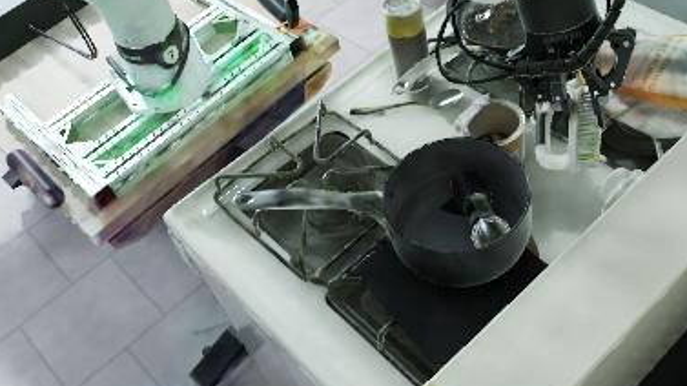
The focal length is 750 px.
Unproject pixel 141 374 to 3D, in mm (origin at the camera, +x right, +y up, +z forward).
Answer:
(-524, -470, 1984)

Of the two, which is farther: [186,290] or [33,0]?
[186,290]

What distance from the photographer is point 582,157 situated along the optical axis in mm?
771

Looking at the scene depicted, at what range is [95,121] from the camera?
1.513 m

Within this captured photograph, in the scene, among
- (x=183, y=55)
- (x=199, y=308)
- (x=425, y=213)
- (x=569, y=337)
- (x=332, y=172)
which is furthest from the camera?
(x=199, y=308)

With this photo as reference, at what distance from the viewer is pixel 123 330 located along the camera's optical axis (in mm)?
2082

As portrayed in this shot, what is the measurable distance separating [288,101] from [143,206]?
14.18 inches

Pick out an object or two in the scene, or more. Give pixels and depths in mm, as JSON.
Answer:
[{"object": "white scrub brush", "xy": [587, 144], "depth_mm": 770}, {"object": "grate", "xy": [303, 233], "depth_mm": 961}, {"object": "pot", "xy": [409, 219], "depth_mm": 921}]

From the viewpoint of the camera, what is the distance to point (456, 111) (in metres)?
1.100

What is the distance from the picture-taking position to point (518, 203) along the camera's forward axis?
888mm

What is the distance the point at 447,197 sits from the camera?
93.3cm

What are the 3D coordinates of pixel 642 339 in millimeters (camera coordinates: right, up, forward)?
(239, -117, 596)

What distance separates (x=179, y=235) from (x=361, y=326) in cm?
29.9

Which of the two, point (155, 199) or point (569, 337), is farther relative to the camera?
point (155, 199)

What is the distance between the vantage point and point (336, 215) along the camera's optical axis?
1019 millimetres

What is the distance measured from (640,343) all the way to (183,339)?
5.239ft

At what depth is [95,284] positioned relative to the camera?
220.1 cm

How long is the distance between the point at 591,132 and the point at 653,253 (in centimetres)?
22.3
